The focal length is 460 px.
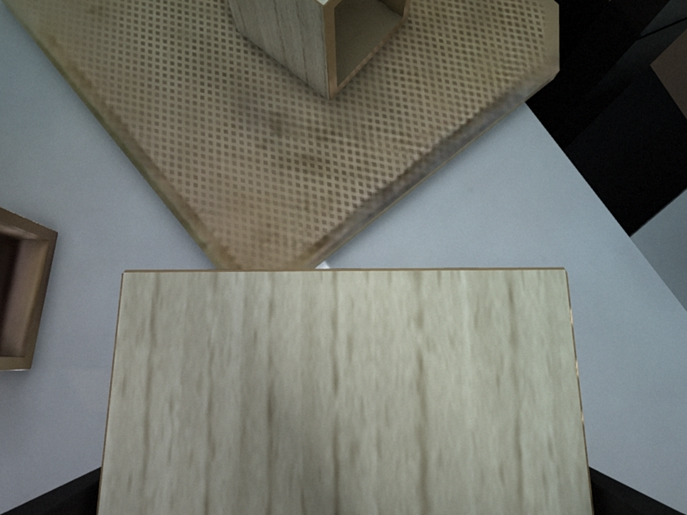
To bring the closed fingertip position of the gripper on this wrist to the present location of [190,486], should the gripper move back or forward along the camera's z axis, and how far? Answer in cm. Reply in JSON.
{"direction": "back", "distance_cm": 2.2}

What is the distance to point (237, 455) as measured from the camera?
0.261 ft

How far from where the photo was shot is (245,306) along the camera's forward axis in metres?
0.085

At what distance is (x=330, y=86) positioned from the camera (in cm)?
29.2

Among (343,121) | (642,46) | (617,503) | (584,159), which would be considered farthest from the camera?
(584,159)

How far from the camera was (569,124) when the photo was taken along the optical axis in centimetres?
62.1

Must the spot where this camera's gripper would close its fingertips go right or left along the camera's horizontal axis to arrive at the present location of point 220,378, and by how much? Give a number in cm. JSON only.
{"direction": "left", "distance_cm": 2.2}

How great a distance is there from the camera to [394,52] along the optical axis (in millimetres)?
316

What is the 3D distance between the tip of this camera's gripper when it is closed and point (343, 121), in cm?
24.6

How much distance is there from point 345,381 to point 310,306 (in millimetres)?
15

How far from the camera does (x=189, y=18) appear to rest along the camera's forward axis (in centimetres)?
32.3

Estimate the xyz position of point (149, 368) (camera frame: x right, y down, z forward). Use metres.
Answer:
(-0.035, 0.020, 0.083)

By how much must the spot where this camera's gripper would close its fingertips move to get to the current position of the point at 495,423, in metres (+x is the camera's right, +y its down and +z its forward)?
(0.026, -0.019, -0.021)

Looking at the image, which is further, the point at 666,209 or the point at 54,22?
the point at 666,209

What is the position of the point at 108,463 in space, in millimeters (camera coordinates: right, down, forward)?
(-40, 35, 80)

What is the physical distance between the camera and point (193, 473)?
0.079 metres

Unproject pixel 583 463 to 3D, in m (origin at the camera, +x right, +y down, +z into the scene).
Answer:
(0.041, 0.035, 0.078)

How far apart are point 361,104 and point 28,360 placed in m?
0.259

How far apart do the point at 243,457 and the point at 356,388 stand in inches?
0.88

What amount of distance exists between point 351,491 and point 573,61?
0.593 metres

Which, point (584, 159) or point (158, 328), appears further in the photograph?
point (584, 159)

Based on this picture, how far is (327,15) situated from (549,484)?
0.228m

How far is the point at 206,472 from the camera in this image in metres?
0.079

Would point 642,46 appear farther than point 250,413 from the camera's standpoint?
Yes

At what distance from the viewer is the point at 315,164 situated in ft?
0.977

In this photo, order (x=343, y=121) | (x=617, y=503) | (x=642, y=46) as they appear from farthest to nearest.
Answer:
(x=642, y=46)
(x=343, y=121)
(x=617, y=503)

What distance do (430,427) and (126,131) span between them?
29.5cm
